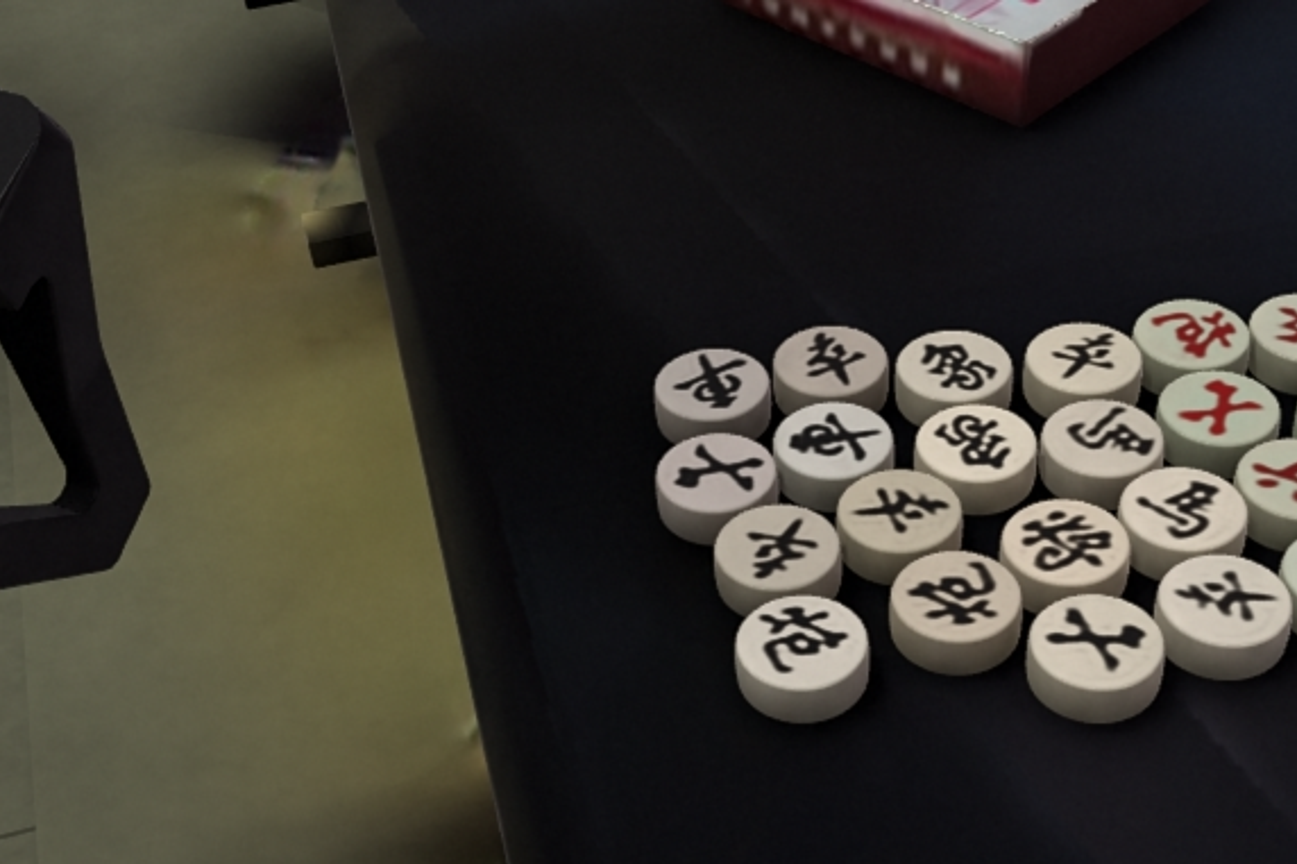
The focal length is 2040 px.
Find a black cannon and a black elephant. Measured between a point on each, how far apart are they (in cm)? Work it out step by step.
Black cannon: pixel (967, 608), depth ≈ 40.9 cm
Black elephant: pixel (962, 438), depth ≈ 44.7 cm
Offset across the image ≈ 3.6 cm
Depth offset = 44.7 - 40.9 = 3.8 cm
Straight-line distance = sqrt(offset across the image^2 + depth offset^2) = sqrt(3.6^2 + 3.8^2) = 5.2 cm
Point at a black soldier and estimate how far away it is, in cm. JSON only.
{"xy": [1207, 602], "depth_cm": 40.6}
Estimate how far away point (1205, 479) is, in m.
0.433
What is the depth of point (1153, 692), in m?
0.398
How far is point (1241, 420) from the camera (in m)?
0.446
